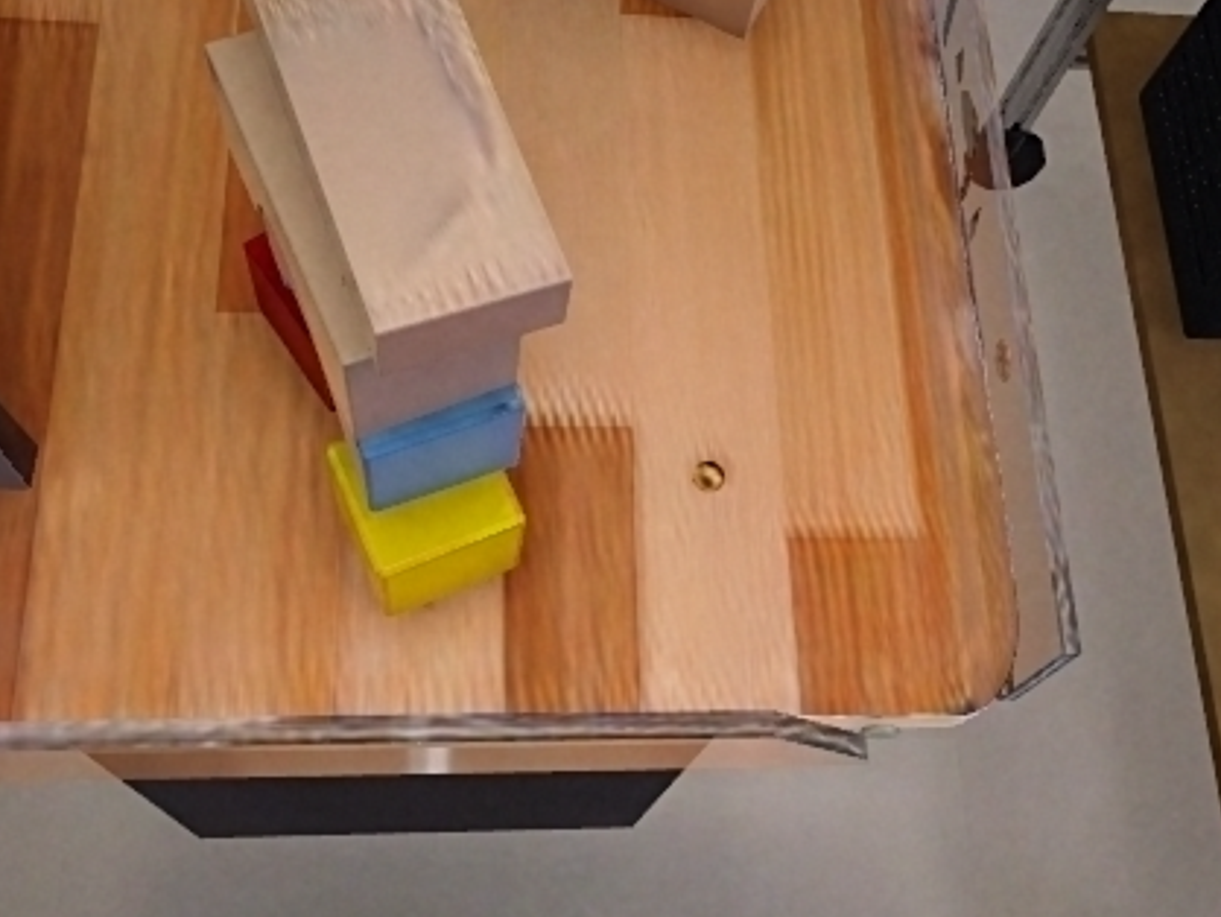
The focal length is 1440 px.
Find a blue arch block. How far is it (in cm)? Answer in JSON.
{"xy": [483, 439], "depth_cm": 25.1}
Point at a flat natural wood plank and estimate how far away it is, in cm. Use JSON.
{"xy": [334, 30], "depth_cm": 21.4}
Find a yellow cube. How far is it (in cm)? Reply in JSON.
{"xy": [389, 544], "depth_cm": 26.3}
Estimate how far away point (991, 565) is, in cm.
31.1
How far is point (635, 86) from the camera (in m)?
0.34
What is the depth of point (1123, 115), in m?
0.83
